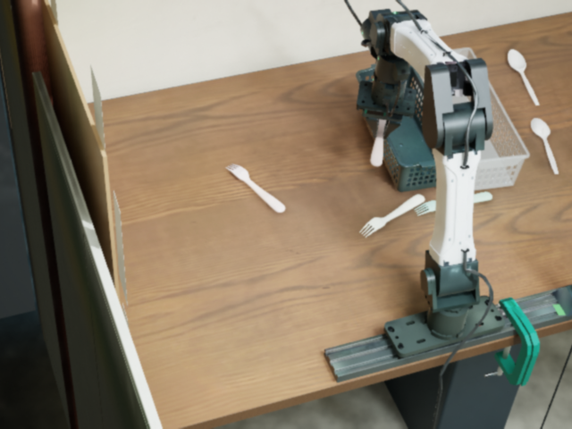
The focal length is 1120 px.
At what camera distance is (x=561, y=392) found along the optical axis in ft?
9.073

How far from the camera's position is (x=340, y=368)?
1.839 metres

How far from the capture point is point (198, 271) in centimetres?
199.1

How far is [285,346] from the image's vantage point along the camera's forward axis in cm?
188.8

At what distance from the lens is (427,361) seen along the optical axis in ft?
6.193

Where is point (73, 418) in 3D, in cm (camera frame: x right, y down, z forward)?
(-43.1, 41.5, 226.5)

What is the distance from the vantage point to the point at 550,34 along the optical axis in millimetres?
2543

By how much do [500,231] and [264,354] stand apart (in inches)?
21.08

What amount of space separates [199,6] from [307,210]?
468 mm

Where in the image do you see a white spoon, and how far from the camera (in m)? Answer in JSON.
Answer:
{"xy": [517, 63], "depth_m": 2.455}

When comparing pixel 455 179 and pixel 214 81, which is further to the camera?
pixel 214 81

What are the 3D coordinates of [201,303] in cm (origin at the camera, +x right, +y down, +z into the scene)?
(-14.7, 15.4, 194.1)

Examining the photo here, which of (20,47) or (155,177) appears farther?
(155,177)

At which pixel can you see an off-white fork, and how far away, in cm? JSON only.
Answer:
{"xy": [401, 209], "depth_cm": 211.9}

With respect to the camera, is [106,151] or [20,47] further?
[106,151]

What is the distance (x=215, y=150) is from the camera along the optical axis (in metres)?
2.211

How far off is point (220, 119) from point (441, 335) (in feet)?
2.278

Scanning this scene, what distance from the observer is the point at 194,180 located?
214.9 centimetres

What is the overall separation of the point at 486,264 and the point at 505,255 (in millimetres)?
45
